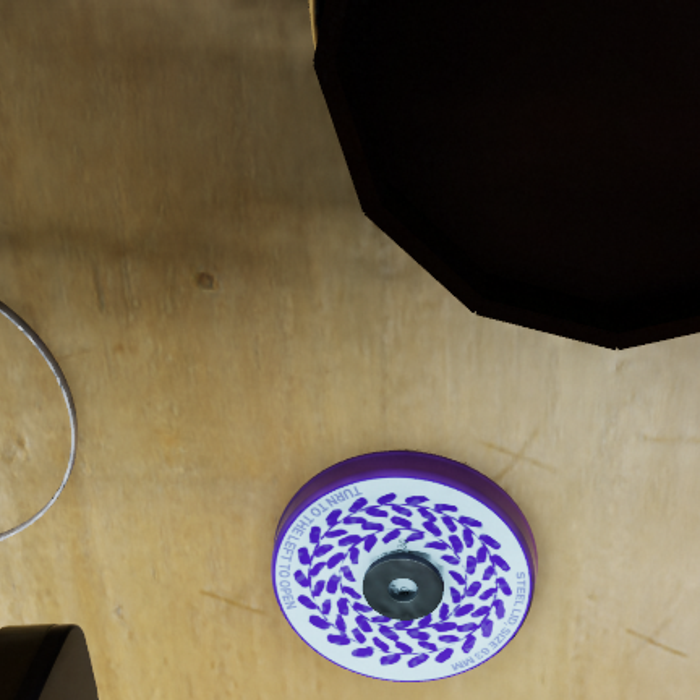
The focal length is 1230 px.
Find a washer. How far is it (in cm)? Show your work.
Position in the image: (376, 600)
Endpoints: (362, 586), (443, 586)
Apparent span = 443 - 362 = 81 px
Actual span: about 2.0 cm
Depth = focal length * actual span / apparent span = 1230 * 2.0 / 81 = 30.4 cm
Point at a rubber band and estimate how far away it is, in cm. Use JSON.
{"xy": [15, 320], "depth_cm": 27.8}
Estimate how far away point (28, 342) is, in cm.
28.3
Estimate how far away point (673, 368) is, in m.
0.285
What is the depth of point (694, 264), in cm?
13.5
